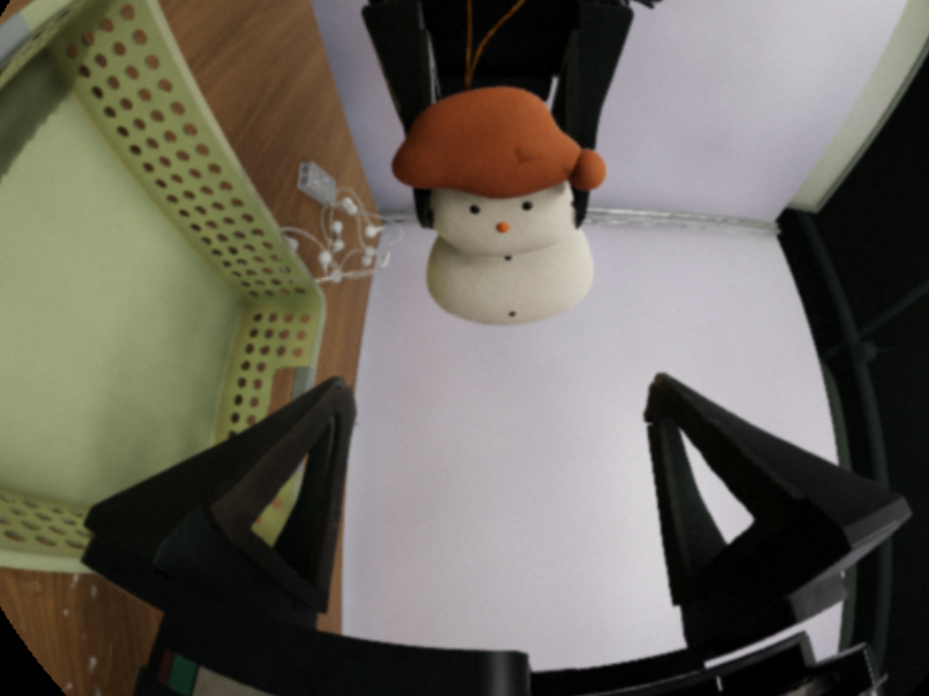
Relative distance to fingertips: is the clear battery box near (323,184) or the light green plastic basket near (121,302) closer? the light green plastic basket
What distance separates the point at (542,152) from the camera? 9.8 centimetres
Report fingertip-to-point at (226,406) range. 26.5 centimetres
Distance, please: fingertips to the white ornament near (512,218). 5.4 centimetres
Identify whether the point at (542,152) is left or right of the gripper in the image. right
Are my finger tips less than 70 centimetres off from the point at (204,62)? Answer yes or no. yes
